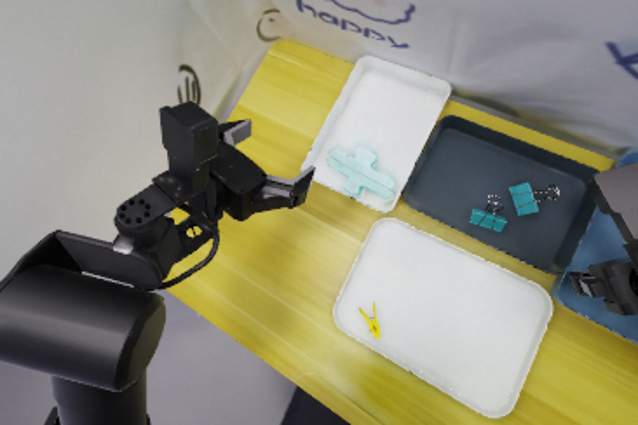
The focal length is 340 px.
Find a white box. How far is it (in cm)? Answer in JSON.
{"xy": [377, 108], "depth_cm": 69.0}
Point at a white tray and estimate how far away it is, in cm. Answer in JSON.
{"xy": [426, 324], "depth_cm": 58.3}
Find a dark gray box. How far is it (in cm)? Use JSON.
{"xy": [476, 157], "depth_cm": 62.6}
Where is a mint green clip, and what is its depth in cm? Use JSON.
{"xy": [361, 159], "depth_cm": 65.6}
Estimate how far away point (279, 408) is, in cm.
129.8
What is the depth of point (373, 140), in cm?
67.7
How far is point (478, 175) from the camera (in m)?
0.618
